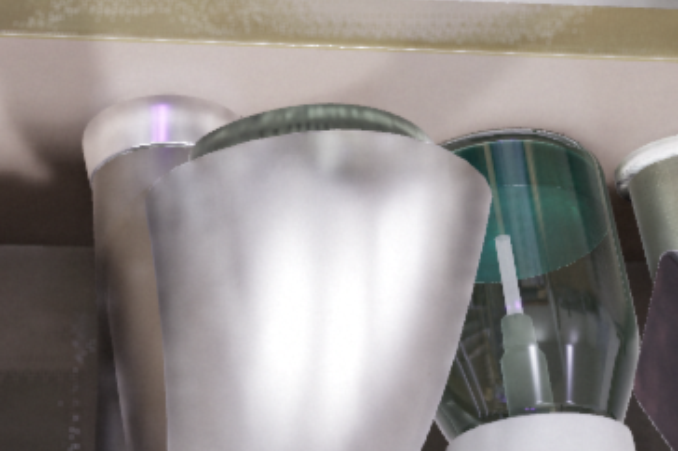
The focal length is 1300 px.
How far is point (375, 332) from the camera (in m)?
0.174
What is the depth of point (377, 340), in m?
0.174
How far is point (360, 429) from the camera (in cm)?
17.9
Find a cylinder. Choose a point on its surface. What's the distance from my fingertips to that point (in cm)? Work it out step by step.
Where the fingertips would meet: at (291, 272), depth ≈ 17.3 cm
Cylinder: at (131, 131), depth ≈ 41.4 cm
Ahead = object depth - fingertip depth = 41.4 - 17.3 = 24.1 cm
Right of the fingertips ≈ -2.8 cm
Down from the fingertips ≈ -2.4 cm
Total distance = √(ahead² + right² + down²) = √(24.1² + (-2.8)² + (-2.4)²) = 24.4 cm
